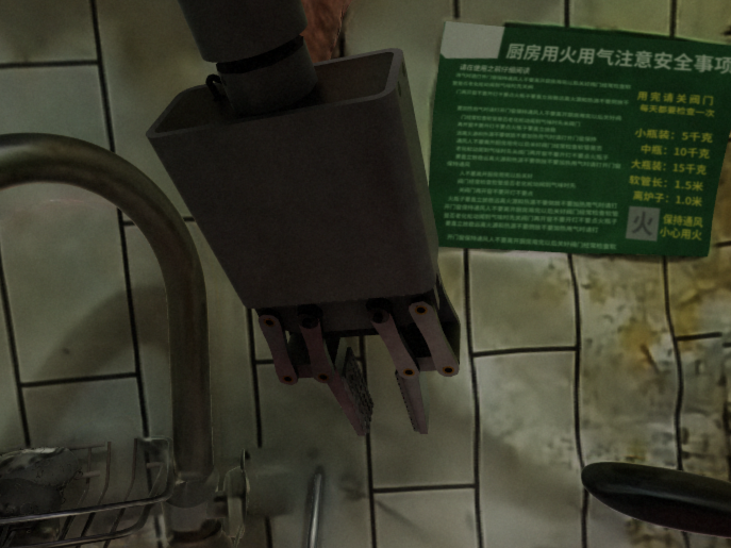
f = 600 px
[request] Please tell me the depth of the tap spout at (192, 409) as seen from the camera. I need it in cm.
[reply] 35
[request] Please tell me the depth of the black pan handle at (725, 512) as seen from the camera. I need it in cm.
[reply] 31
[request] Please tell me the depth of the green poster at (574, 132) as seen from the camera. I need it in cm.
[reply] 40
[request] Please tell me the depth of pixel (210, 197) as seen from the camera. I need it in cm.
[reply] 24
